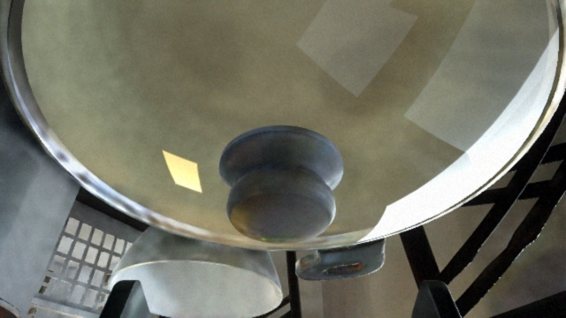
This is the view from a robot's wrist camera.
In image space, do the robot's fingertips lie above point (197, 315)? yes
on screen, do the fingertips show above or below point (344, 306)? above
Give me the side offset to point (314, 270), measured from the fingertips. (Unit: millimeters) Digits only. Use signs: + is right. 30
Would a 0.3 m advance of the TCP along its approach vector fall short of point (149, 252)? no
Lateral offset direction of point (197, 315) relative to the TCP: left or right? left
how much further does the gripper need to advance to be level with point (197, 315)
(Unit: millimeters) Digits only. 166
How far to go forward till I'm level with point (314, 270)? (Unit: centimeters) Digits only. 15.1
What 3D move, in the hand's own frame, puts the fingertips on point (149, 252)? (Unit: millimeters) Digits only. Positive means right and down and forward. [-104, 115, 121]
